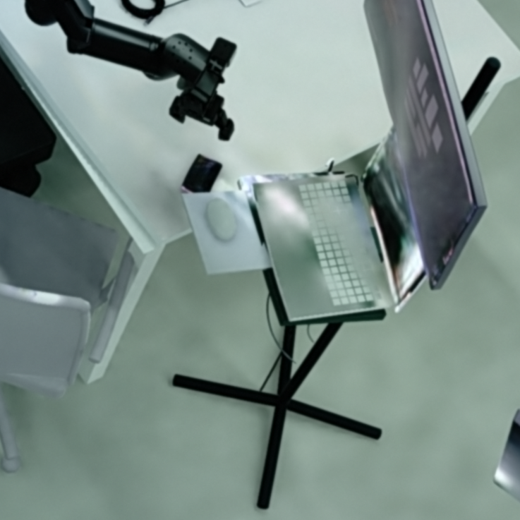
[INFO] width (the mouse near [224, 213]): 0.06 m
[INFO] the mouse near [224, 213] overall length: 0.09 m
